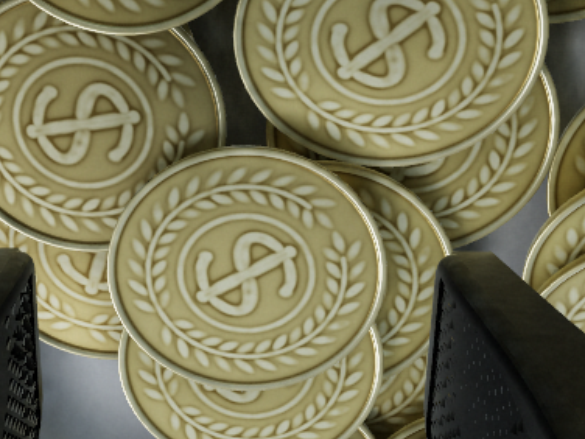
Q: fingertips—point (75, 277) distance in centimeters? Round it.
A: Approximately 3 cm.
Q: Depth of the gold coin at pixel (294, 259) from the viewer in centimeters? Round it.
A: Approximately 14 cm.
